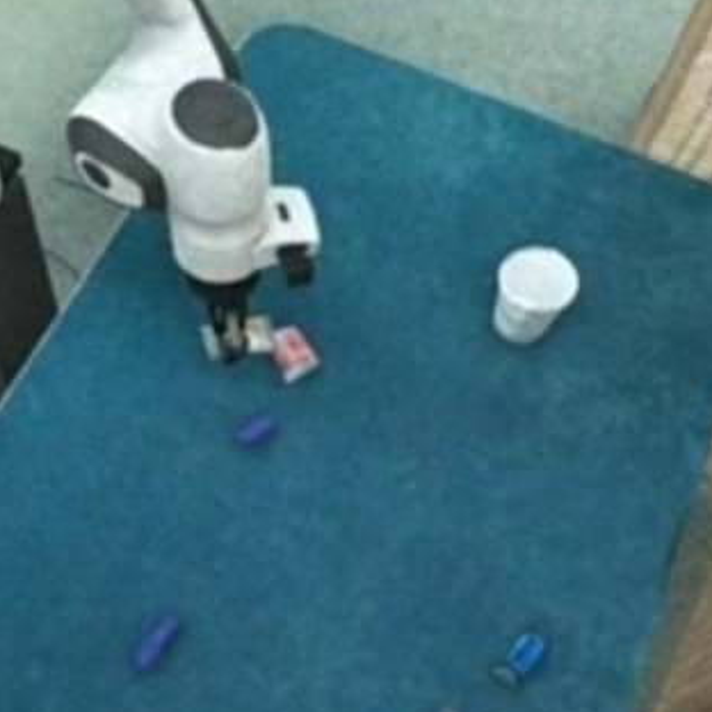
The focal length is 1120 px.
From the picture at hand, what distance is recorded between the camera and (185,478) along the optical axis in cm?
116.0

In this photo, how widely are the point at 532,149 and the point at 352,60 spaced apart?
0.260 m

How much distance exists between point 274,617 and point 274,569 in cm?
4.9

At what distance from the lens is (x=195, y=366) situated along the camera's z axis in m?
1.224

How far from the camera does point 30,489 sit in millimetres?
1136

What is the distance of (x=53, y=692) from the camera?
104.2 centimetres

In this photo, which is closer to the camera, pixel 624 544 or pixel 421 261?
pixel 624 544

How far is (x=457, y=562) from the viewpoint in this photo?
1147mm

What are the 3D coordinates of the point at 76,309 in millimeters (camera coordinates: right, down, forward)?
(-314, -52, 1243)

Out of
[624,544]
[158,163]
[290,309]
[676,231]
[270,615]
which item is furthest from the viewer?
[676,231]

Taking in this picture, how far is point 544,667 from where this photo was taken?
110.4 cm

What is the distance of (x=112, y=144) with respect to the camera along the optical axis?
0.906 metres

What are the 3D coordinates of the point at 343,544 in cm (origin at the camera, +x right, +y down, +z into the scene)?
(-1.3, 19.3, 114.3)

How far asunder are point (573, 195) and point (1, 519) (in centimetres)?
77.1

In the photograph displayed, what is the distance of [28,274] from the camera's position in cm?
145.0

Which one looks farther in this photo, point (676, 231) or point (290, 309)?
point (676, 231)

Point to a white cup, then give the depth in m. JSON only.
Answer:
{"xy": [521, 309], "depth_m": 1.205}

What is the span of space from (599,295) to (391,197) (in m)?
0.271
